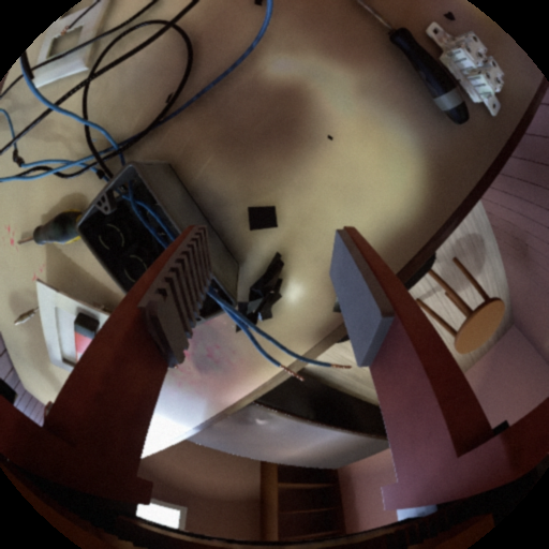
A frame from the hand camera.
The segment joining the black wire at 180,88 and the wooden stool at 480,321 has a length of 117.8 centimeters.
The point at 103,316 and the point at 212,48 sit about 23.8 centimeters from each other.
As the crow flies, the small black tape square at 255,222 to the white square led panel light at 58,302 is 20.8 centimeters.
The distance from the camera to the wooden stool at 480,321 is 70.8 centimeters.
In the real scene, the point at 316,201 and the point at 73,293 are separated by 26.7 centimeters, point to point.
